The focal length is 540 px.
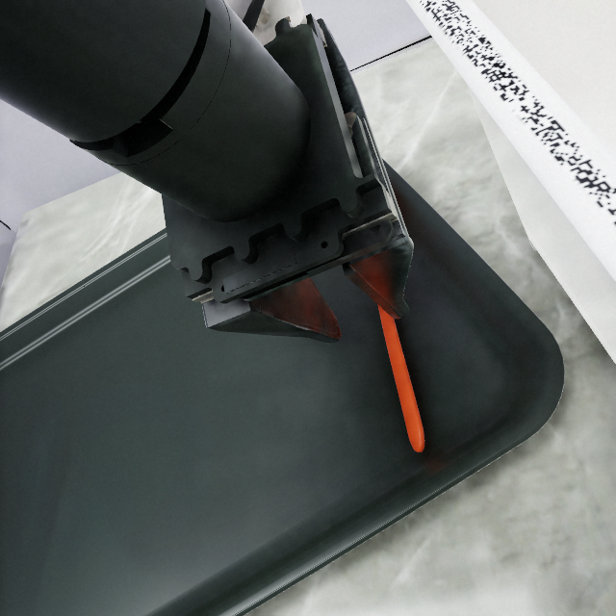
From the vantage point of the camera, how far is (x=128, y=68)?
0.386 ft

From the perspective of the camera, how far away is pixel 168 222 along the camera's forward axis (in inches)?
7.81

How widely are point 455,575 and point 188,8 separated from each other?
0.220 m

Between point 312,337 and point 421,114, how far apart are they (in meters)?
0.216

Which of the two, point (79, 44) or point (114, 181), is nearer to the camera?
point (79, 44)

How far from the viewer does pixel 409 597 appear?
220mm

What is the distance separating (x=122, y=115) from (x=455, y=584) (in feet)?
0.684

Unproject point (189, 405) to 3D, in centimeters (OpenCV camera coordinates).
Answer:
(-6.8, 5.6, 30.9)

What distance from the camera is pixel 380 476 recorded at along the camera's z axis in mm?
248

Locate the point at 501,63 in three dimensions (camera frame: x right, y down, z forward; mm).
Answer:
(42, -53, 116)

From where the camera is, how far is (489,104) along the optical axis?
0.113m

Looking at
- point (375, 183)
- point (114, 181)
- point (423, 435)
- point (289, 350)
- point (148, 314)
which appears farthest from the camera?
point (114, 181)

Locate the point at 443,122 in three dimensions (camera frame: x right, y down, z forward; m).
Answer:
(0.092, -0.127, 0.367)

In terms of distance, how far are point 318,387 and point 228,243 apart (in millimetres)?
125

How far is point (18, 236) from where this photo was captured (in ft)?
1.593

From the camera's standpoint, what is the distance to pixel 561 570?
8.14 inches

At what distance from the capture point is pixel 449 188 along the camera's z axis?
333 mm

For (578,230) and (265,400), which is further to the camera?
(265,400)

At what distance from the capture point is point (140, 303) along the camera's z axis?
1.220 feet

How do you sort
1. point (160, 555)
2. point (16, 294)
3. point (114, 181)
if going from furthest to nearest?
1. point (114, 181)
2. point (16, 294)
3. point (160, 555)

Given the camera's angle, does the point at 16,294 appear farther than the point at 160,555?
Yes

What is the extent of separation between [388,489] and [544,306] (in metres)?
0.119
